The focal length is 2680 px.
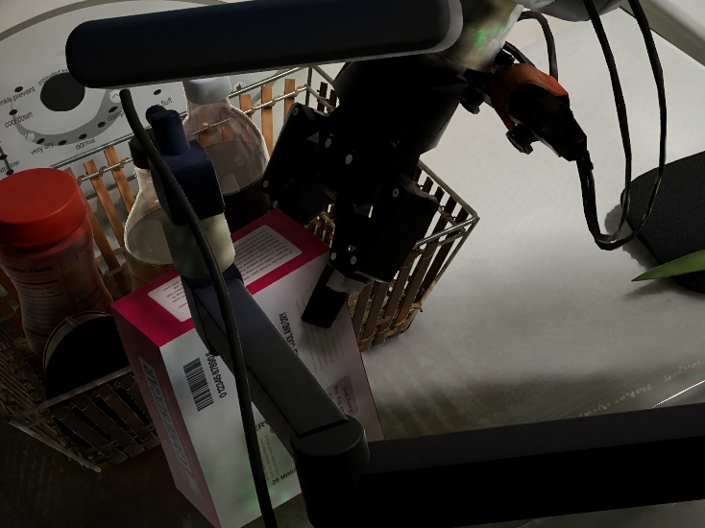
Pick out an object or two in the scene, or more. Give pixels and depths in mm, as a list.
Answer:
- slatted basket (31,411): 1670 mm

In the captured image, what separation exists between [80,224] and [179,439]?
26.2 centimetres

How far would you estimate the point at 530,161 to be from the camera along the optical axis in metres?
1.955

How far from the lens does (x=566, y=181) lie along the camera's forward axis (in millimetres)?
1925

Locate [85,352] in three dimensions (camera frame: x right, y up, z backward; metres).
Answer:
(-0.178, -0.059, -1.786)

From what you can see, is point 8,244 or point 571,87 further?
point 571,87

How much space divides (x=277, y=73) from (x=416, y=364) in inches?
12.85

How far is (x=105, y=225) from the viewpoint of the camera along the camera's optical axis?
1.982 meters

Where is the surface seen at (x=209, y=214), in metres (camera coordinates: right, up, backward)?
(-0.062, 0.021, -1.157)

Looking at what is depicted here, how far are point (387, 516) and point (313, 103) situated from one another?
3.238 ft

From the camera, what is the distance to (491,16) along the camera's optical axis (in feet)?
5.032

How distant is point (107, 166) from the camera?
1.975 metres

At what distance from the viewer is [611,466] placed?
1044 millimetres

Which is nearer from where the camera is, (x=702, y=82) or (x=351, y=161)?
(x=351, y=161)

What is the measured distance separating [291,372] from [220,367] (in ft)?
1.512

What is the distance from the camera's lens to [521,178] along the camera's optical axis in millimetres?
1940

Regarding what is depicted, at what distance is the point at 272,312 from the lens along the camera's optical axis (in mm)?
1558

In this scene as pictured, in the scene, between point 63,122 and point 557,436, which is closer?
point 557,436
